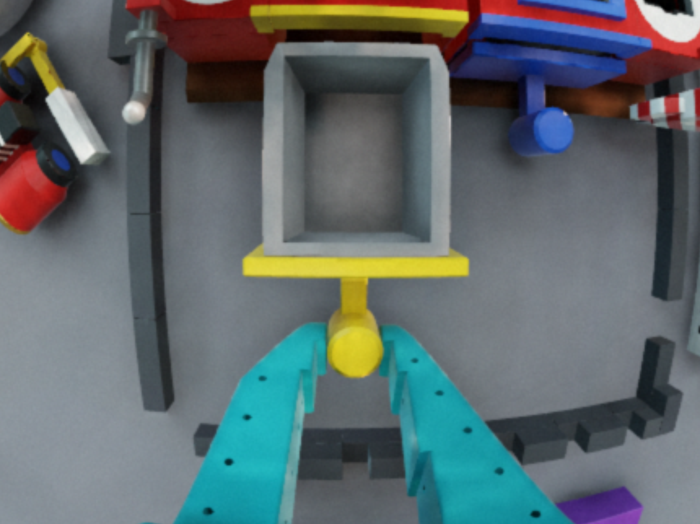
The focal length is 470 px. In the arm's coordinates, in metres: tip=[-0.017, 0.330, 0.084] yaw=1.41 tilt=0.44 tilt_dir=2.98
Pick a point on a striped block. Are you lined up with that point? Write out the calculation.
Striped block: pixel (694, 111)
Where the gripper would land: (315, 295)
Gap right in the image ≈ 0.095 m
Gap up in the image ≈ 0.053 m
Image right, in the arm's axes = (cos(yaw), sin(yaw)) = (cos(1.41), sin(1.41)) = (0.160, 0.987)
Image up, in the arm's axes = (-sin(yaw), cos(yaw)) = (-0.987, 0.160)
Move = gap right · image right + gap up · image up = 0.095 · (0.160, 0.987) + 0.053 · (-0.987, 0.160) = (-0.037, 0.102) m
Goal = tip + move = (-0.017, 0.330) + (-0.037, 0.102) = (-0.054, 0.432) m
Distance to move = √((-0.037)² + 0.102²) = 0.109 m
Lined up (within 0.02 m)? 0.109 ≥ 0.02, so no
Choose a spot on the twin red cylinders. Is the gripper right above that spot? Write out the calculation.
Twin red cylinders: pixel (2, 124)
Where the gripper would land: (315, 295)
Gap right in the image ≈ -0.092 m
Gap up in the image ≈ 0.053 m
Image right, in the arm's axes = (cos(yaw), sin(yaw)) = (cos(1.41), sin(1.41)) = (0.160, 0.987)
Image up, in the arm's axes = (-sin(yaw), cos(yaw)) = (-0.987, 0.160)
Move = gap right · image right + gap up · image up = -0.092 · (0.160, 0.987) + 0.053 · (-0.987, 0.160) = (-0.067, -0.082) m
Goal = tip + move = (-0.017, 0.330) + (-0.067, -0.082) = (-0.084, 0.248) m
Distance to move = √((-0.067)² + (-0.082)²) = 0.106 m
Lined up (within 0.02 m)? 0.106 ≥ 0.02, so no
